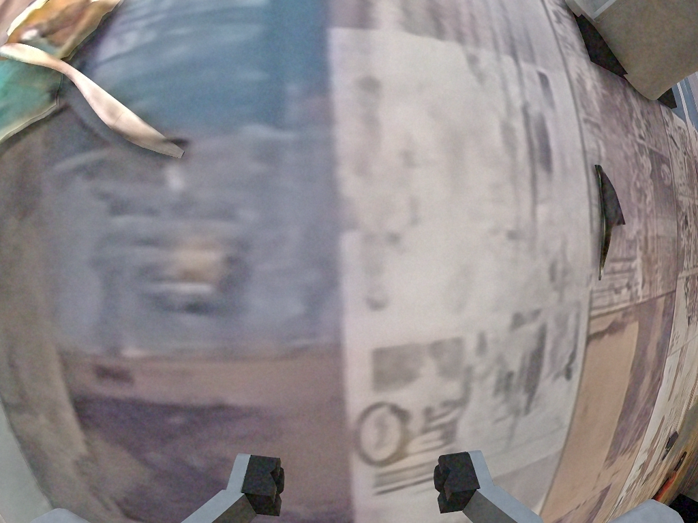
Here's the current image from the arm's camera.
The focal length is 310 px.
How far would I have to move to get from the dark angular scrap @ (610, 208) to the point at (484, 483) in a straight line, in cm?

That's roughly 20.1 cm.

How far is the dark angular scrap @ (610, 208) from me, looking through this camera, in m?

Looks like 0.167 m.

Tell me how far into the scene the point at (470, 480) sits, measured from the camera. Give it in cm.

I'd say 7.8 cm.

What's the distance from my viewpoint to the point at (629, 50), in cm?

About 14.4 cm.

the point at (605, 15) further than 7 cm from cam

Yes

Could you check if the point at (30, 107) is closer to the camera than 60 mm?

No

